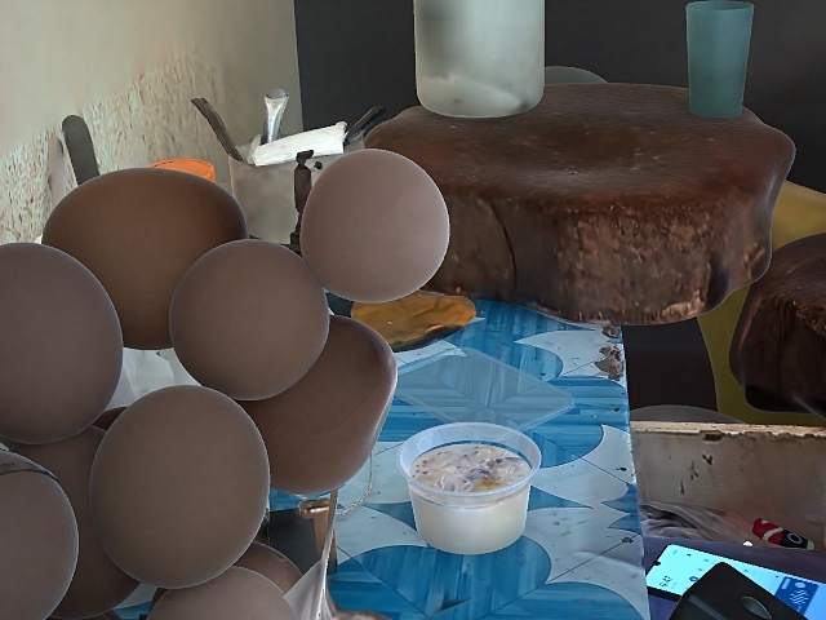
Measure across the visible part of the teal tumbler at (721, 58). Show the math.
Actual size ≈ 6.6 cm
Opposite edges: (688, 58), (747, 58)
Apparent size = 747 − 688 = 59 px
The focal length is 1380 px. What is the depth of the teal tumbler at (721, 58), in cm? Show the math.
Distance from the camera = focal length × actual size / apparent size = 1380 × 6.6 / 59 = 154.4 cm
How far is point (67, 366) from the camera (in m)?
0.75
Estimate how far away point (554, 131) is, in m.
1.60
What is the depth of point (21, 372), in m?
0.74
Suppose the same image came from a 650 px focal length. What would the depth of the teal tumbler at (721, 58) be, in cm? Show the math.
Distance from the camera = focal length × actual size / apparent size = 650 × 6.6 / 59 = 72.7 cm
